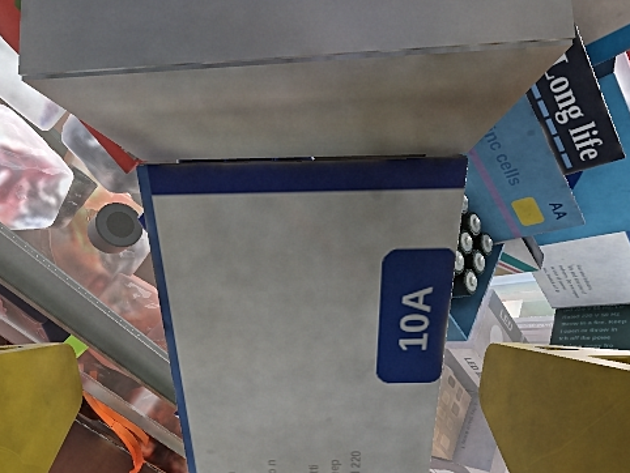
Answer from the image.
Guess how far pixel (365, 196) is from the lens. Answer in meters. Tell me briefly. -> From where the picture was taken, pixel (365, 196) is about 0.075 meters away.
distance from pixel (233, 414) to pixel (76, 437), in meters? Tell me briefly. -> Measured point to point, pixel (233, 414) and pixel (76, 437) are 0.919 meters apart.
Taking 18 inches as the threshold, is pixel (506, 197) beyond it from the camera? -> no
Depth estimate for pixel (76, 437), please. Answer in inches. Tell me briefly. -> Pixel (76, 437) has a depth from the camera of 30.8 inches.
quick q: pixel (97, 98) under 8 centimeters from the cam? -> yes
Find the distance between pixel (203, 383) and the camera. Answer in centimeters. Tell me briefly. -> The estimated depth of pixel (203, 383) from the camera is 8.5 centimeters.
